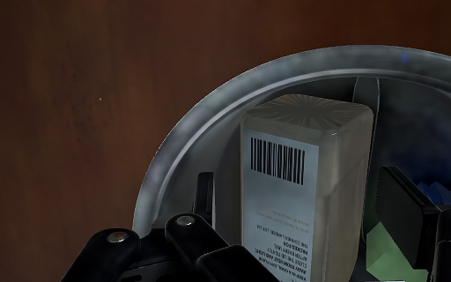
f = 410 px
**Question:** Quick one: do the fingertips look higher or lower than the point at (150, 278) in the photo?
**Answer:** Higher

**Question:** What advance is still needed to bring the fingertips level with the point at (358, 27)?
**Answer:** About 4.1 centimetres

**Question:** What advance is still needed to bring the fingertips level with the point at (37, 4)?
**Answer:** About 9.3 centimetres

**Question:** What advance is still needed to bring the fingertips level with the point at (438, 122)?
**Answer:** About 2.1 centimetres

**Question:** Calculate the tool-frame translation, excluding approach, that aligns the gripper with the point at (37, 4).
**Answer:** 13.4 centimetres left and 6.7 centimetres up

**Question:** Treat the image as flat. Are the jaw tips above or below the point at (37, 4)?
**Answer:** Below

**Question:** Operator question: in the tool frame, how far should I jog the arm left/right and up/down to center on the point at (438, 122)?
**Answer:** 6.8 centimetres right and 2.0 centimetres up

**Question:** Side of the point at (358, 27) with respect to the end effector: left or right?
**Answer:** Right

